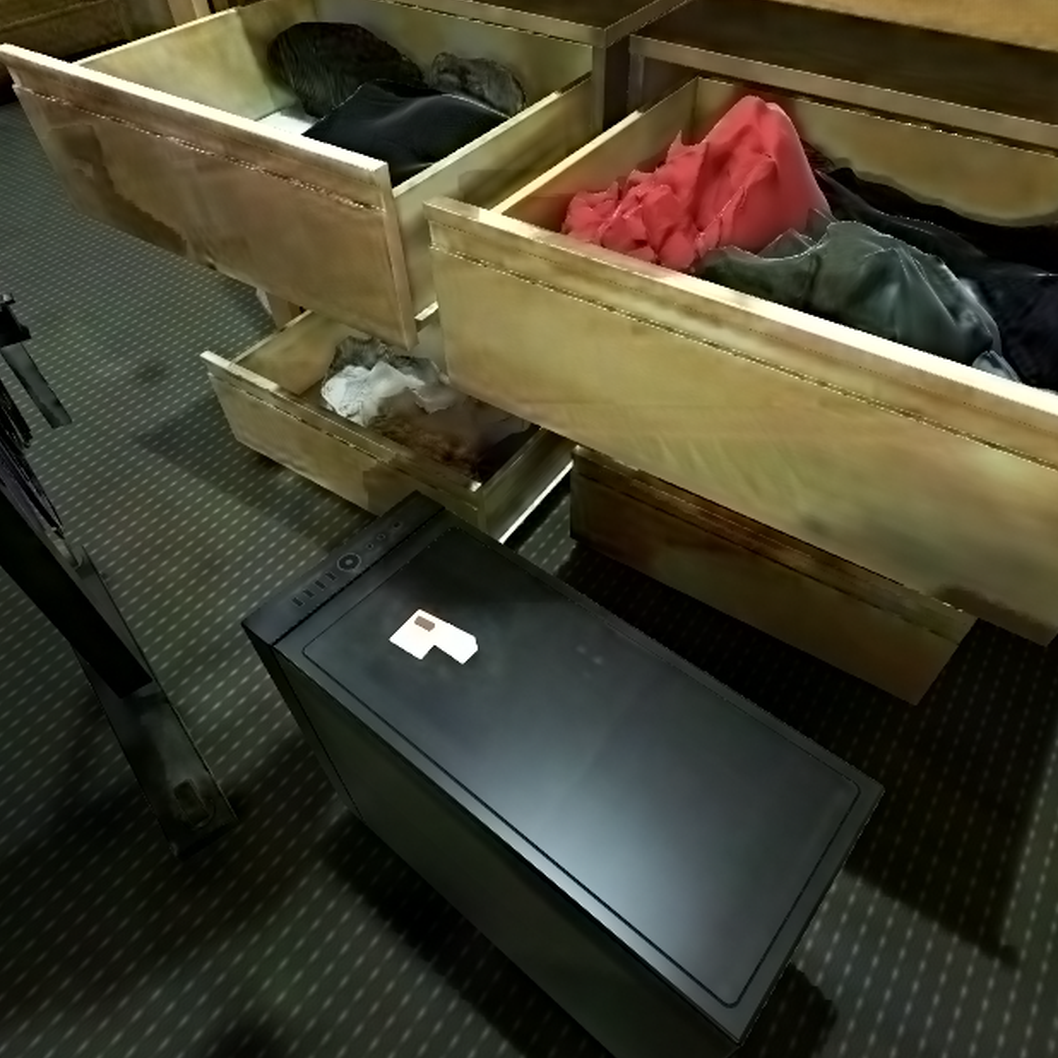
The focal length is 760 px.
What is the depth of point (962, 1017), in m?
0.91
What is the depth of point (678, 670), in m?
0.68
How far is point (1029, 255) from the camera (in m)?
0.78
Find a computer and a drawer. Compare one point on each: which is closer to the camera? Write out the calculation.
Computer: pixel (675, 928), depth ≈ 54.5 cm
Drawer: pixel (771, 418), depth ≈ 61.3 cm
Compare the depths: 54.5 < 61.3
Closer: computer
